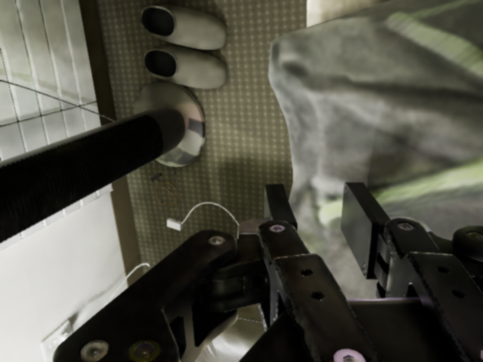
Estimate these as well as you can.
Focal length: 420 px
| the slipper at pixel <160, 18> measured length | 0.3 m |
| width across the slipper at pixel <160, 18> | 0.1 m |
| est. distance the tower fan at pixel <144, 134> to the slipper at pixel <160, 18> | 0.4 m |
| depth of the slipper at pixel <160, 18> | 1.3 m |
